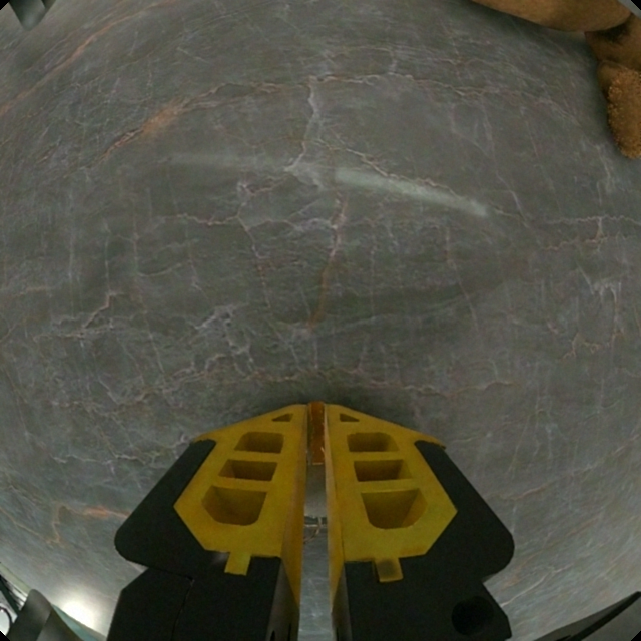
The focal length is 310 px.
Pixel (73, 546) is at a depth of 4 inches.
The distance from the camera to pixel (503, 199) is 4 inches.
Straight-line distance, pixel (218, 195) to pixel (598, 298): 6 inches.
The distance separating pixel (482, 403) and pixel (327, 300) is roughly 3 inches.
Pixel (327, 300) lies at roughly 4 inches from the camera.
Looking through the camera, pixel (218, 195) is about 4 inches away.
